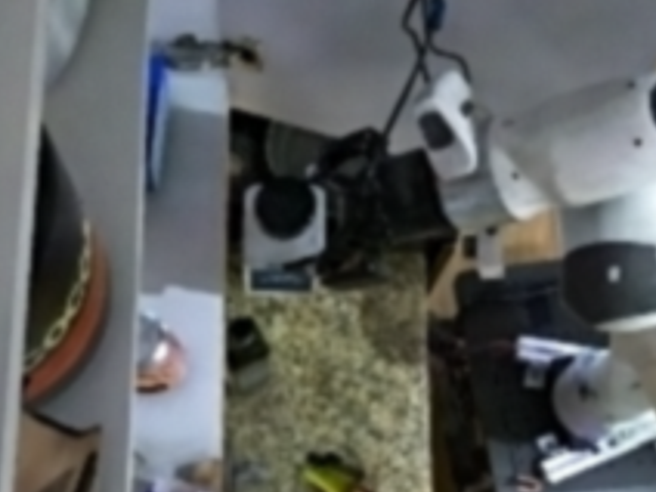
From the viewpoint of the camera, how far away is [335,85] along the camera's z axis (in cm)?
104.6

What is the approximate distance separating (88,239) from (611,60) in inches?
20.36

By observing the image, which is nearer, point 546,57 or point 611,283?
point 611,283

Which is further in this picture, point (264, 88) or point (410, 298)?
point (410, 298)

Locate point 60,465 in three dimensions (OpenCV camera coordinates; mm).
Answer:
(-169, 139, 553)

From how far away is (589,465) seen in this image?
1.685 m

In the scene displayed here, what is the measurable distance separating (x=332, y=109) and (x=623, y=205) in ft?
1.350

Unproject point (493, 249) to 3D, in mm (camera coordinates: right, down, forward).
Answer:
(141, 6, 848)

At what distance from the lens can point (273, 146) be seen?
5.567ft

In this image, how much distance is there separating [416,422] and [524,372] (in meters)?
0.263

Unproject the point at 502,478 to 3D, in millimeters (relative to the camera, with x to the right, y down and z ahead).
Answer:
(308, 418, 1678)

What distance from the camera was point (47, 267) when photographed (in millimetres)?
494

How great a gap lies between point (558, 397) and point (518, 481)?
165mm

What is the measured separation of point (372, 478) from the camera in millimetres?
1593

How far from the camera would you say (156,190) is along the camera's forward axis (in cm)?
104.5

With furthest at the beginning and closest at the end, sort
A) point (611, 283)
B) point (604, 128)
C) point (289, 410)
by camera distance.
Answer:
point (289, 410), point (611, 283), point (604, 128)

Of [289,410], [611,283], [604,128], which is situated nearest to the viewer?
[604,128]

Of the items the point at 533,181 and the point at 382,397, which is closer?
the point at 533,181

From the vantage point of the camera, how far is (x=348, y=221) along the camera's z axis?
84.4cm

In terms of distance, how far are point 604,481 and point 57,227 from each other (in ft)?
4.748

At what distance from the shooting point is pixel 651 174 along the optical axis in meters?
0.719

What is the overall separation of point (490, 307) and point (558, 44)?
100.1 cm

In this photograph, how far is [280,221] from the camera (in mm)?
833
